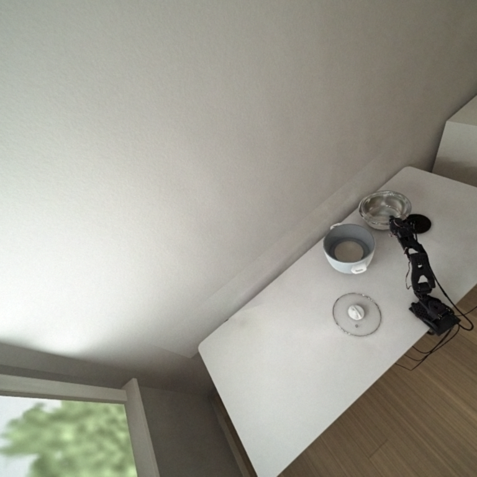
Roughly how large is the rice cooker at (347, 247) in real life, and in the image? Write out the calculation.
Physical span ≈ 23.5 cm
Opposite edges: (337, 270), (359, 225)
Apparent span = √((359 − 337)² + (270 − 225)²) = 50 px
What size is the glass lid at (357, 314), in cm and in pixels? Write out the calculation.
Physical span ≈ 19.0 cm
Opposite edges: (357, 293), (357, 336)
Apparent span = 336 − 293 = 43 px
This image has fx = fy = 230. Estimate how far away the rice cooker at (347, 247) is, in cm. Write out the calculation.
Depth = focal length × physical span ÷ apparent span = 230 × 23.5 ÷ 50 = 108.1 cm
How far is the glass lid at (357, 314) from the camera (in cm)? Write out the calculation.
Depth = focal length × physical span ÷ apparent span = 230 × 19.0 ÷ 43 = 101.6 cm
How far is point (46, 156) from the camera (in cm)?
51.5
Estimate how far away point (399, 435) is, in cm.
129.0
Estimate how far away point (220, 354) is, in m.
1.180
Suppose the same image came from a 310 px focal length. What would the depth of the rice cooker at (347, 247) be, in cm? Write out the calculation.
Depth = focal length × physical span ÷ apparent span = 310 × 23.5 ÷ 50 = 145.7 cm
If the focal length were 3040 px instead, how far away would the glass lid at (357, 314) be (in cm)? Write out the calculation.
Depth = focal length × physical span ÷ apparent span = 3040 × 19.0 ÷ 43 = 1343.3 cm
